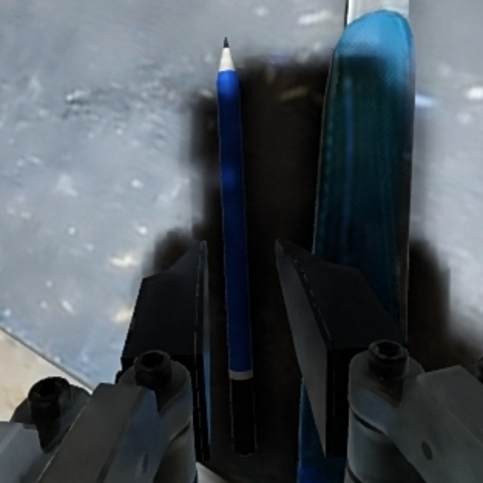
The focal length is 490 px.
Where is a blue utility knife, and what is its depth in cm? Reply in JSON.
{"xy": [355, 82], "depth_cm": 14.5}
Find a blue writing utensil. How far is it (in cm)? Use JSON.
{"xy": [226, 138], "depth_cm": 15.9}
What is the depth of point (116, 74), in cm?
17.3
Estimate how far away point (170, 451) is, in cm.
6.5
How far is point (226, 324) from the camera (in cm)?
16.2
